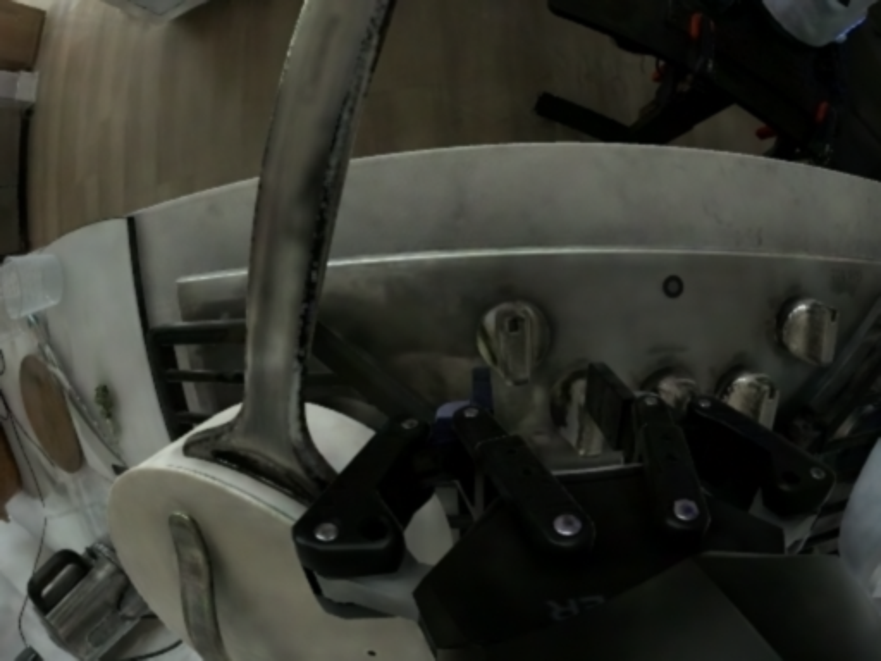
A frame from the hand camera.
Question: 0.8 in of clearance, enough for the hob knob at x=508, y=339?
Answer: Nope.

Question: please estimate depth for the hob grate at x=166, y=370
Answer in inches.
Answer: 10.4

